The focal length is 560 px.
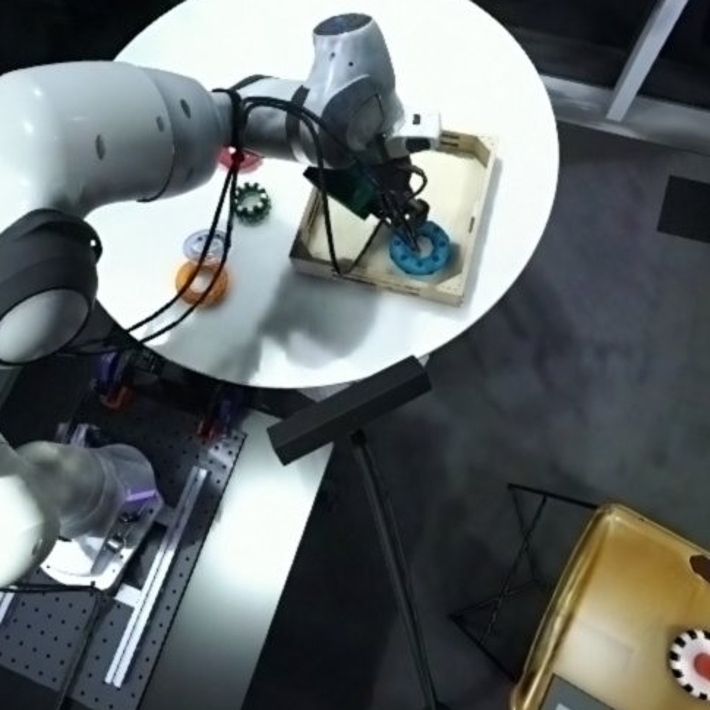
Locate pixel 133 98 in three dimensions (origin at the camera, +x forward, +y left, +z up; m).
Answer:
(0.406, 0.163, 0.189)

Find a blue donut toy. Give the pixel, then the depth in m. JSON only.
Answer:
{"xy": [410, 267], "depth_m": 0.880}

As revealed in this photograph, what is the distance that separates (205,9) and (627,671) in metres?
1.499

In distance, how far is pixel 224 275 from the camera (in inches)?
36.79

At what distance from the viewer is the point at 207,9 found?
3.703ft

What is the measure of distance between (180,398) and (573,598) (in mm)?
803

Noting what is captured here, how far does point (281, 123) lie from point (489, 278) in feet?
1.439

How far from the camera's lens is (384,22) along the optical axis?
1.081 metres

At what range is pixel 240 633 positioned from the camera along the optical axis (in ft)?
3.005

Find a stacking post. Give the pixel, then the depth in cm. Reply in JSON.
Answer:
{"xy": [700, 671], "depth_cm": 97.9}

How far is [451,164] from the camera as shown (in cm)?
97.6

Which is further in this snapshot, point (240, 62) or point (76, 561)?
point (240, 62)

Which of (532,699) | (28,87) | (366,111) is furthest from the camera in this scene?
(532,699)

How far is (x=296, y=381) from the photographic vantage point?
895mm

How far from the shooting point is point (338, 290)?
931 mm

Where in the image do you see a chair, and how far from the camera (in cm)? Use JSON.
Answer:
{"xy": [590, 622], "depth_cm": 105.2}

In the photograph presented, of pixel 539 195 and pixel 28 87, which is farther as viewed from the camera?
pixel 539 195

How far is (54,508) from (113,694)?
44.4 cm

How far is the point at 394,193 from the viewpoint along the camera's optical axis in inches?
31.94

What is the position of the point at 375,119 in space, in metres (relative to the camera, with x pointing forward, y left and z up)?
(0.648, -0.024, 0.278)
